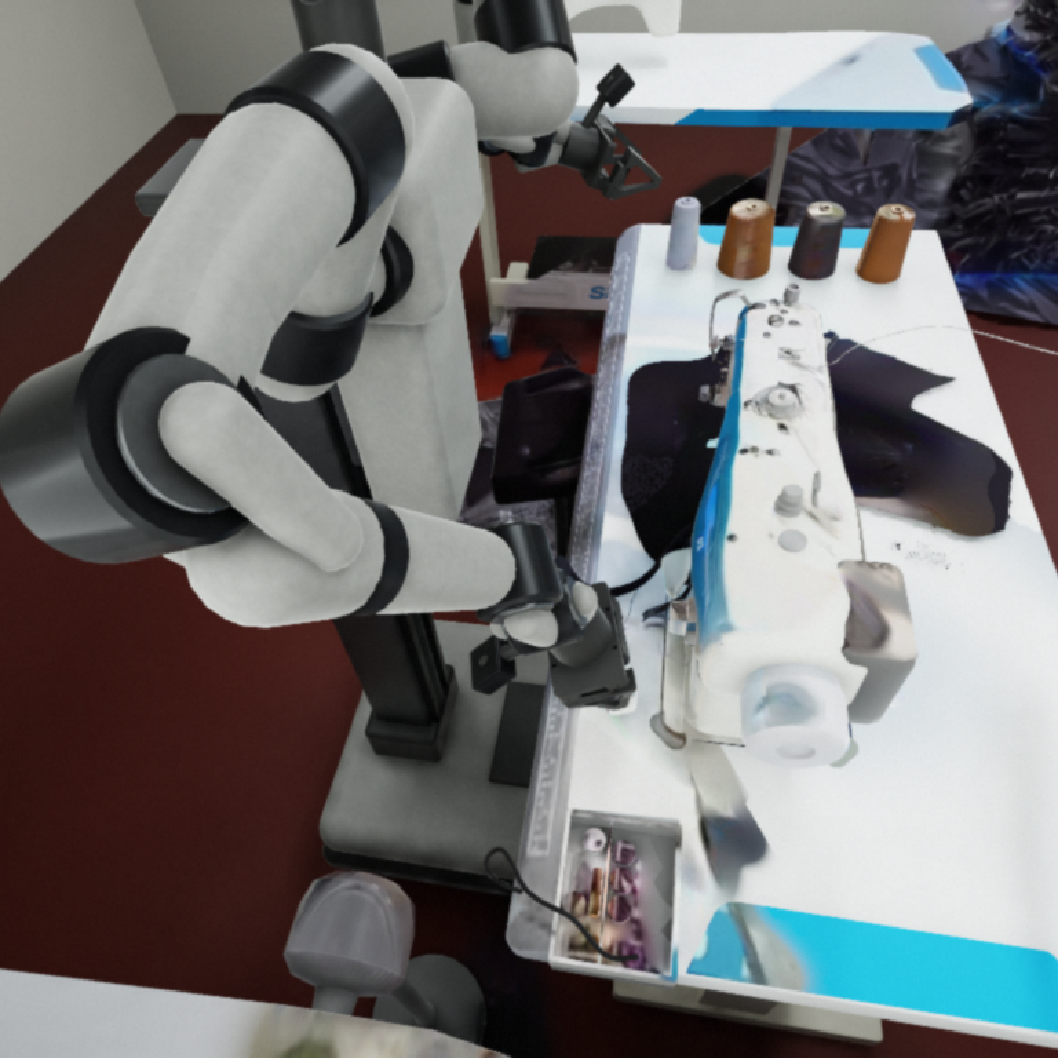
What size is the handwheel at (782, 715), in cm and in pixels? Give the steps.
Physical size ≈ 7.5 cm
Edges: (740, 715), (847, 715)
Size in the image = 847 − 740 = 107 px
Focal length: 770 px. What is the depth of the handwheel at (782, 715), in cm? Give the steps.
Depth = focal length × physical size / size in the image = 770 × 7.5 / 107 = 54.0 cm
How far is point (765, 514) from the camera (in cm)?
64.9
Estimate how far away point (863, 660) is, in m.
0.565
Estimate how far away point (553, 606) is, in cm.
54.6
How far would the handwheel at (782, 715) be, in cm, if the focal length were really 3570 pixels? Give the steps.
Depth = focal length × physical size / size in the image = 3570 × 7.5 / 107 = 250.2 cm
